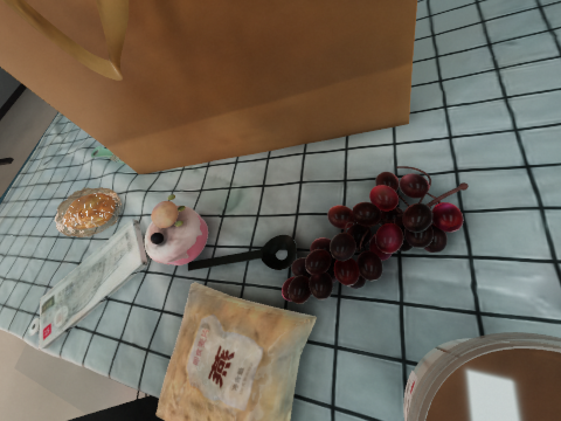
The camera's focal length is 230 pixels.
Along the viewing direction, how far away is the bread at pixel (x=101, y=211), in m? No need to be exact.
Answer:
0.34 meters
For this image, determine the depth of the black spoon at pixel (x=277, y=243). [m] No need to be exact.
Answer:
0.24 meters
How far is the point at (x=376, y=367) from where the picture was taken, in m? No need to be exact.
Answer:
0.17 meters
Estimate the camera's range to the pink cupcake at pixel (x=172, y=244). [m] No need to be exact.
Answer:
0.25 meters
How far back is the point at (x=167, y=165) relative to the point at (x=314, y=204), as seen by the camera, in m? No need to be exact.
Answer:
0.12 meters
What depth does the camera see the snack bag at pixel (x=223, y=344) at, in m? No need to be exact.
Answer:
0.19 meters
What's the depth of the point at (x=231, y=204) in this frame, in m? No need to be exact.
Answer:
0.29 meters
